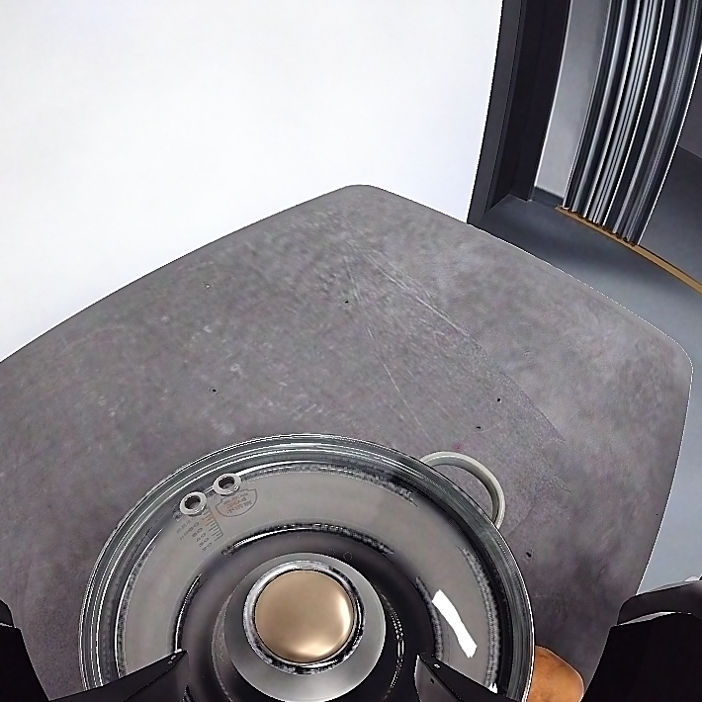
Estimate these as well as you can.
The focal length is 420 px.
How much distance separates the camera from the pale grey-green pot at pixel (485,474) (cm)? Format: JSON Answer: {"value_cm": 25.2}
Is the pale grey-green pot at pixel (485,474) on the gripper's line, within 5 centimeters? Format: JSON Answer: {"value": false}
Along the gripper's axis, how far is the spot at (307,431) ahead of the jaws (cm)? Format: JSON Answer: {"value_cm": 30.4}
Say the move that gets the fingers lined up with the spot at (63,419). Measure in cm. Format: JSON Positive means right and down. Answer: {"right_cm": -28.9, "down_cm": -7.3}
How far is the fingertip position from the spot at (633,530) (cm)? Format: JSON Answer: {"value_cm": 40.5}
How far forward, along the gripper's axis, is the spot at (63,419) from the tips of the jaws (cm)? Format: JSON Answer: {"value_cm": 30.9}
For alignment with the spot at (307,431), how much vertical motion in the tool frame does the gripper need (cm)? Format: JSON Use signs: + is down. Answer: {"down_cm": -6.6}
